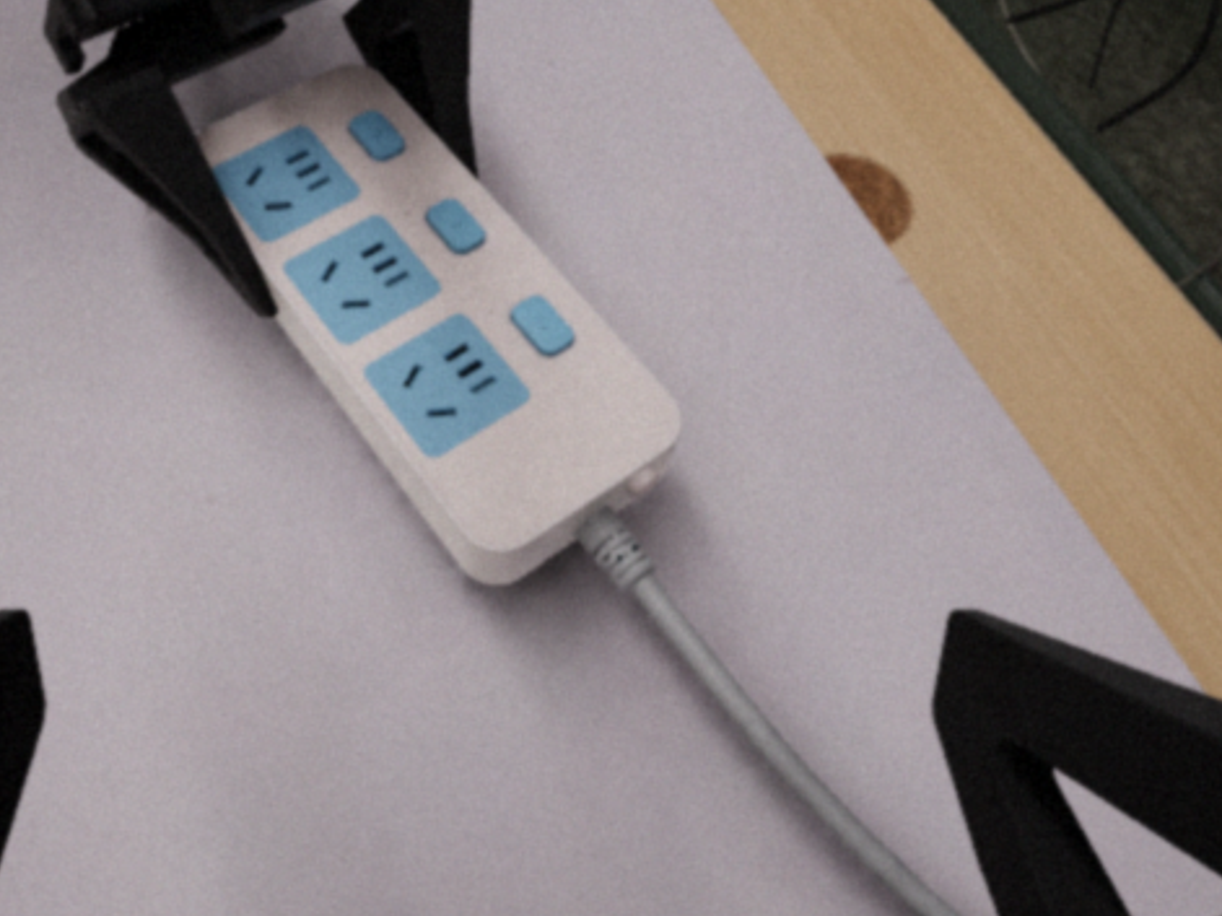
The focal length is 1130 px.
1. Confirm or deny: the white power strip @ [476, 432] is wider than 1.7 inches. True or false?
true
2. how far away is the white power strip @ [476, 432] from the camera in this shot
In inches, please. Roughly is fine. Tell me briefly.
Roughly 12 inches from the viewpoint.
